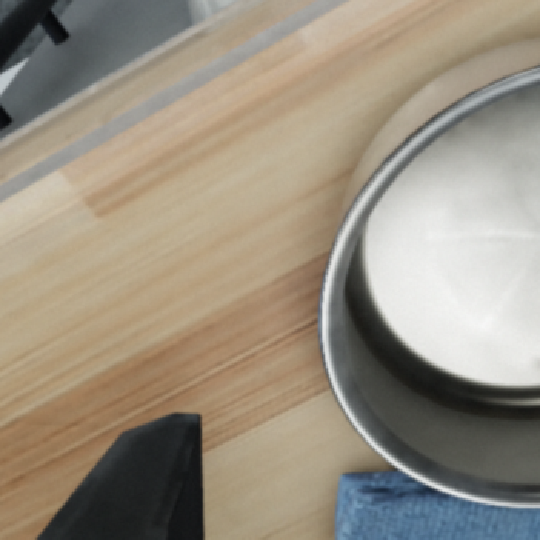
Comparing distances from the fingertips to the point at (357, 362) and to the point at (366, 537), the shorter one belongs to the point at (357, 362).
